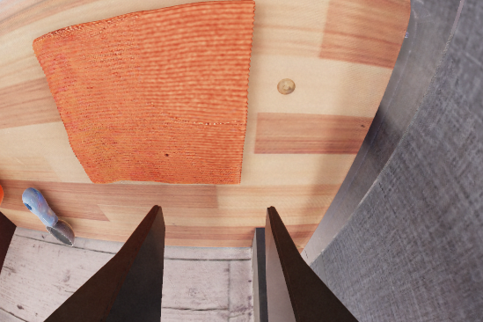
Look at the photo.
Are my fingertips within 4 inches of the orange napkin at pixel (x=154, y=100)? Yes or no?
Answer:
Yes
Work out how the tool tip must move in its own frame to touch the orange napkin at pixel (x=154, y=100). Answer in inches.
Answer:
1.1 inches to the left; 1.6 inches up; 1.3 inches forward
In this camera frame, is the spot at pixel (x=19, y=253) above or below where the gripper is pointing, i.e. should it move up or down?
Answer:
Down
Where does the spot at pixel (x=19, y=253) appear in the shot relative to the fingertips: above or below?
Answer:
Below
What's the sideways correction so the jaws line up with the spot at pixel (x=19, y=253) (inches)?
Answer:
10.7 inches to the left
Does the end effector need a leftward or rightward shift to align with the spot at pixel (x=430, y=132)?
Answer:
Right
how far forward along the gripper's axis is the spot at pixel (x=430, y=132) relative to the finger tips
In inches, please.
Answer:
1.1 inches
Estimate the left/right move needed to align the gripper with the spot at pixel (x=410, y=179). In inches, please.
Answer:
4.6 inches to the right
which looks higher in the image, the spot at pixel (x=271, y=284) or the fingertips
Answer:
The fingertips
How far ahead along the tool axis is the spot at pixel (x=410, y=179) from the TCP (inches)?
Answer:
1.4 inches
